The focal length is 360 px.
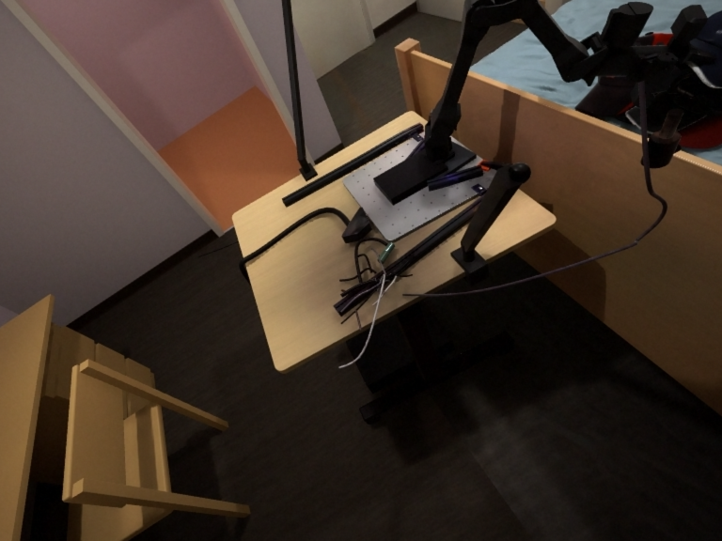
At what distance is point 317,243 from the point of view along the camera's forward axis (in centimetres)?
108.6

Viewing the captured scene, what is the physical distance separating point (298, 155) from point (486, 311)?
3.511ft

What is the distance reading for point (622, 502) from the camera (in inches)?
48.60

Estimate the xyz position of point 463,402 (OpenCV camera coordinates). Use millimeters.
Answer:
(393, 527, 1517)

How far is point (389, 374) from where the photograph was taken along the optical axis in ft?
4.749

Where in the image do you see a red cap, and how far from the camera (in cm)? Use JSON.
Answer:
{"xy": [709, 137], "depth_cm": 93.6}

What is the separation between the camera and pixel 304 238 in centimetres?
111.7

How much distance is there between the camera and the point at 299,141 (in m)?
1.237

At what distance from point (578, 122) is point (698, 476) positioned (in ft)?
3.729

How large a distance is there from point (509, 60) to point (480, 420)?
131.6 cm

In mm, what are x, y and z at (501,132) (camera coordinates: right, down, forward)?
(399, -402, 1125)

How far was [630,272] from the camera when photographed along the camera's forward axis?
40.33 inches

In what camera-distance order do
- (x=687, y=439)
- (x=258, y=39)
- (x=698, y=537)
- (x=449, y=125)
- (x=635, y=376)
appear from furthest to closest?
1. (x=258, y=39)
2. (x=635, y=376)
3. (x=687, y=439)
4. (x=698, y=537)
5. (x=449, y=125)

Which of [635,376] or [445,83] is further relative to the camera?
[635,376]

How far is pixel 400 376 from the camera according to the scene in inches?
59.04

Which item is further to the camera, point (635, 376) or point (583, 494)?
point (635, 376)

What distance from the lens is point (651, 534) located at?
1180 mm

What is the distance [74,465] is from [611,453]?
1.638 meters
